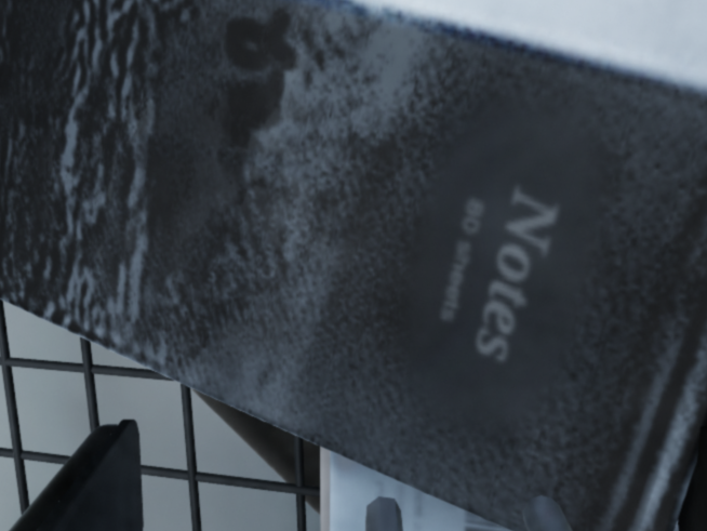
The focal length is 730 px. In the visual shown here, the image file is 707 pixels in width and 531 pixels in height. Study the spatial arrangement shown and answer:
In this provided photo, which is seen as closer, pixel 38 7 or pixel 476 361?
pixel 476 361

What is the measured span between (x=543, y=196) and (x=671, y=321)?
0.087ft

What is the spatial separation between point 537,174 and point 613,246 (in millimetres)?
16

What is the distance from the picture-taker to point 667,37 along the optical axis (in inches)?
3.97

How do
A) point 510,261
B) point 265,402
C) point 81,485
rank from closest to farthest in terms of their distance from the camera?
1. point 81,485
2. point 510,261
3. point 265,402

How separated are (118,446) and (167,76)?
0.07 m

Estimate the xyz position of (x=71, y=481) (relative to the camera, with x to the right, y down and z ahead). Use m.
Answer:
(-0.036, 0.028, 0.095)

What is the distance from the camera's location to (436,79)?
115 millimetres

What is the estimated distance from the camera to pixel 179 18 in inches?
5.26

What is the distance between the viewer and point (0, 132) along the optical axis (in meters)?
0.16

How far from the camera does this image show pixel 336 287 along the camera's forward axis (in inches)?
5.08

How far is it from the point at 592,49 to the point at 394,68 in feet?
0.10

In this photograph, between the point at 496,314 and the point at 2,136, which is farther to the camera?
the point at 2,136

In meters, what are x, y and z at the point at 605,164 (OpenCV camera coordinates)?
(0.038, -0.015, 0.107)

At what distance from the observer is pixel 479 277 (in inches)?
4.64

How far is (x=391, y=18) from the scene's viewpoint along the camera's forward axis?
116 millimetres

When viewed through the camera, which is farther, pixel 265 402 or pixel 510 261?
pixel 265 402

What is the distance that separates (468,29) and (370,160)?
0.03 m

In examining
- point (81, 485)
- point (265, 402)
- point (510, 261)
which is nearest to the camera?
point (81, 485)

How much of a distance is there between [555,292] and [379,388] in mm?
36

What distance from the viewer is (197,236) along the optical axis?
14.0cm

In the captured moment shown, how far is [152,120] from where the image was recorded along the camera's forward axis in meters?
0.14

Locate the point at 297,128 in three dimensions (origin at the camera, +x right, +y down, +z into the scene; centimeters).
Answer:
(-1.0, -2.4, 12.6)
